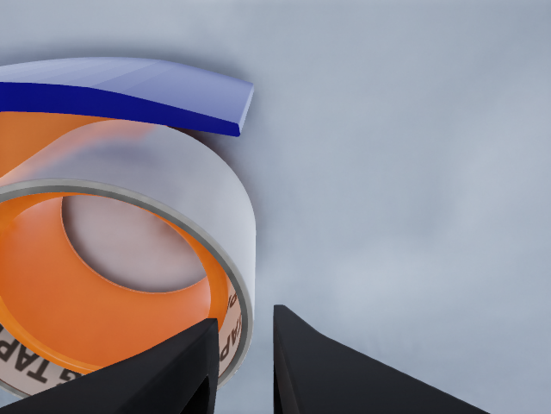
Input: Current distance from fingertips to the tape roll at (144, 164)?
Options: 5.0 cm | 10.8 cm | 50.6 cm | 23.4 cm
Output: 5.0 cm
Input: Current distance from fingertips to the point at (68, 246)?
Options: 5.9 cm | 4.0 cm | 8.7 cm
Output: 8.7 cm
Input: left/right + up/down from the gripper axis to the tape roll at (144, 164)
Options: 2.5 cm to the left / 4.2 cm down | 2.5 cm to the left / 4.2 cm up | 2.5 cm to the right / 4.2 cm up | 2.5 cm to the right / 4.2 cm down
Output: 2.5 cm to the left / 4.2 cm up
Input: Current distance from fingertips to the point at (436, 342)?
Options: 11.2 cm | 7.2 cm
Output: 11.2 cm
